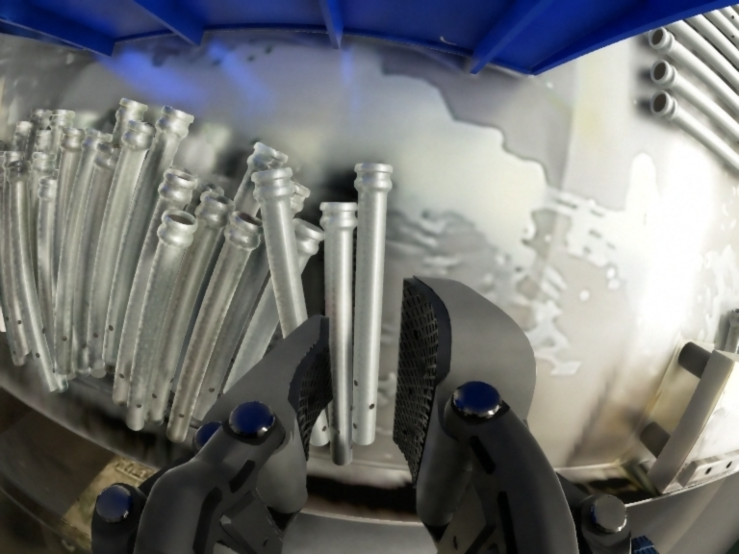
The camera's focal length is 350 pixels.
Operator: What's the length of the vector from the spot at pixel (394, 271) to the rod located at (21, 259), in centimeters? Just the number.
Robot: 19.3
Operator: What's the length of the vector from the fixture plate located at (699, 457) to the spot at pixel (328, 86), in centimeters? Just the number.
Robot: 29.2
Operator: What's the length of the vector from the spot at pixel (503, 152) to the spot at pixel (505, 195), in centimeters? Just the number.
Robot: 1.9
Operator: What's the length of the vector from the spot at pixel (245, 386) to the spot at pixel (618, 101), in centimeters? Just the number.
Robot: 19.8
